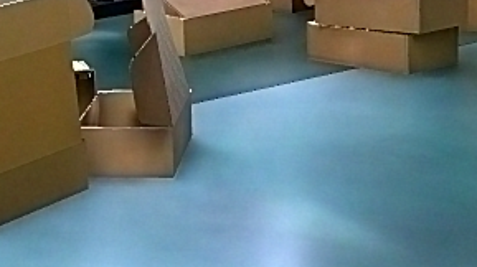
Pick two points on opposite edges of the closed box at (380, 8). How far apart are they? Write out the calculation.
Real size ≈ 21.7 cm
Edges: (315, 9), (468, 7)
Size in the image = sqrt((468 - 315)^2 + (9 - 7)^2) = 153 px
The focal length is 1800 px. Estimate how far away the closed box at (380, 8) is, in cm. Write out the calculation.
Depth = focal length * real size / size in the image = 1800 * 21.7 / 153 = 255.3 cm
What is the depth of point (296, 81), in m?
2.464
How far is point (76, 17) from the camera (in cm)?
191.0
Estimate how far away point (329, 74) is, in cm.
250.0
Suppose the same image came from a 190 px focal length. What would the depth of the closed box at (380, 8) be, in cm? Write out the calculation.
Depth = focal length * real size / size in the image = 190 * 21.7 / 153 = 26.9 cm
